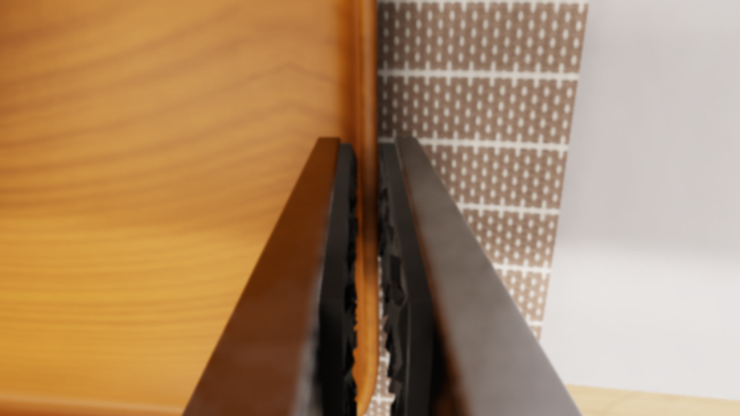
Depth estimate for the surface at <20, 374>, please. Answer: 12.7 cm
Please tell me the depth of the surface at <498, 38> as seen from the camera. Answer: 8.9 cm
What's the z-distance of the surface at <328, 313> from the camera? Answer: 4.2 cm
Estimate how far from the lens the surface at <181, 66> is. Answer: 9.5 cm
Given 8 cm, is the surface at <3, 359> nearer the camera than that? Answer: No
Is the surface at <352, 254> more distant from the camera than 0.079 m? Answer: No
